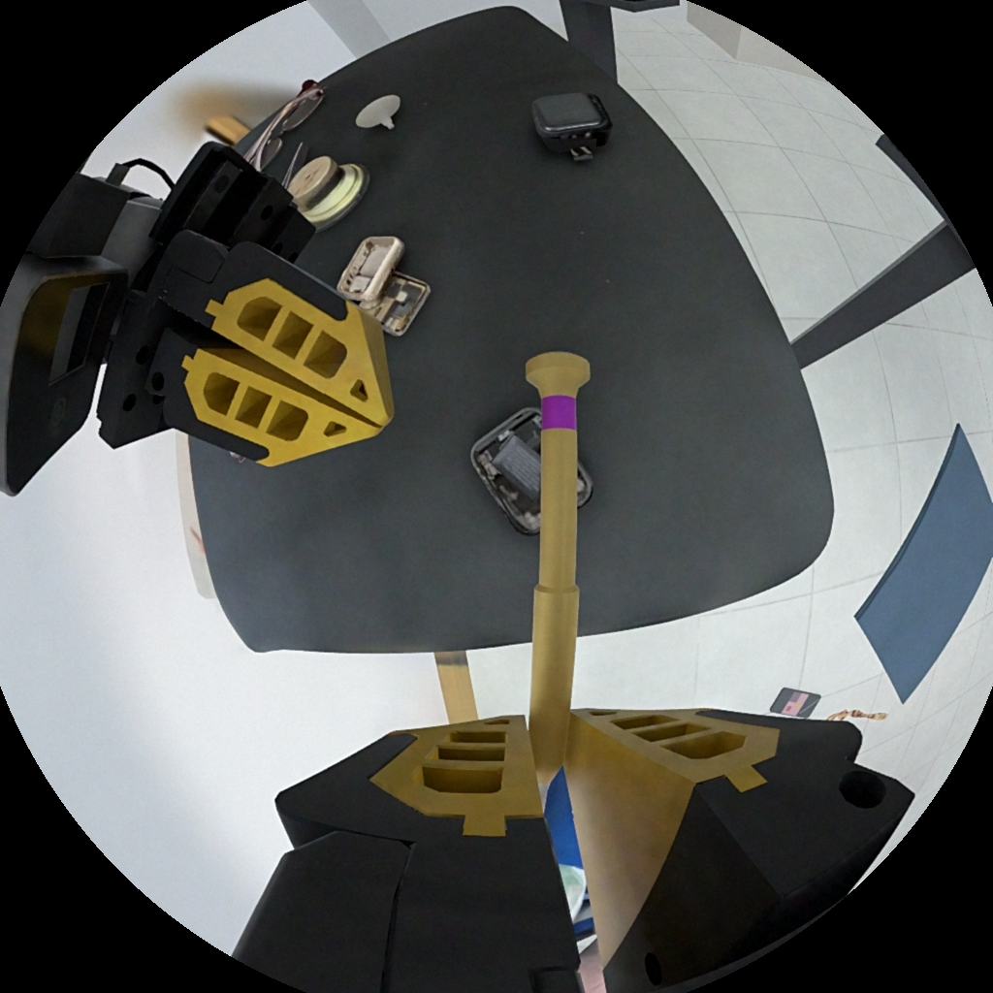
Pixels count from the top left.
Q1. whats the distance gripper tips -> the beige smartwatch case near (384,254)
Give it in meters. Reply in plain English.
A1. Straight-line range from the fingertips to the beige smartwatch case: 0.226 metres.

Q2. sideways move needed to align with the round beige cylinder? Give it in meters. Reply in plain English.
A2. The left/right displacement of the round beige cylinder relative to the tool tip is 0.124 metres left.

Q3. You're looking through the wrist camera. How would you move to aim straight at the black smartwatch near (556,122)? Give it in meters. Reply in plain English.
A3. The end effector points straight at the black smartwatch near (556,122) after shifting 0.020 metres right and 0.263 metres up.

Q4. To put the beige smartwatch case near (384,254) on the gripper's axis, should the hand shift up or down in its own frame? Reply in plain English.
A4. In the gripper frame, the vertical direction toward the beige smartwatch case near (384,254) is up.

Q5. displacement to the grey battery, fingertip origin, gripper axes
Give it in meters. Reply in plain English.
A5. The TCP reaches the grey battery after a tool-frame translation of 0.002 metres left, 0.071 metres up and 0.058 metres forward.

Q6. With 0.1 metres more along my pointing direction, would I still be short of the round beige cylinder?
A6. no

